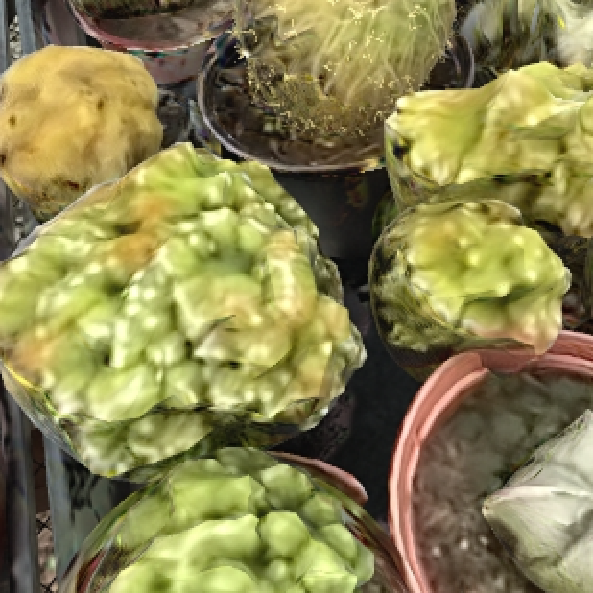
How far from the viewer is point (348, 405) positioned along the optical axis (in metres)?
0.326

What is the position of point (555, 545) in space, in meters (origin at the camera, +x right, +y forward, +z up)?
(0.062, 0.213, -0.059)

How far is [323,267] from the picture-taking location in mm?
261

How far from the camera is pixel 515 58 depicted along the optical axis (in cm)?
30.8

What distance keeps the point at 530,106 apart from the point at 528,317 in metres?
0.056

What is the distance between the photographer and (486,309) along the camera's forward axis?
0.232 m

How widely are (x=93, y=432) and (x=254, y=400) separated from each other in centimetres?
4.0

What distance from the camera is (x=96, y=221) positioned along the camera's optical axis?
0.774ft

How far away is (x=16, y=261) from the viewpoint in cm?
22.8

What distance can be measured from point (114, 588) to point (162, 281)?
0.070 metres

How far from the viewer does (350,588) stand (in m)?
0.210

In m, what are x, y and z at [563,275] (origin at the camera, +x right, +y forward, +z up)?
(0.070, 0.225, 0.006)

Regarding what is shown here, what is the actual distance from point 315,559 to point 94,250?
93mm

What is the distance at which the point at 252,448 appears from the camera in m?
0.234

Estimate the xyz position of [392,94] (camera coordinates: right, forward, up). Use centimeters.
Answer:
(3.1, 26.9, 6.4)

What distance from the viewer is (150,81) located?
0.979ft

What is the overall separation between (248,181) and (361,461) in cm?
12.2

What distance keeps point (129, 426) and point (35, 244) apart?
55 mm
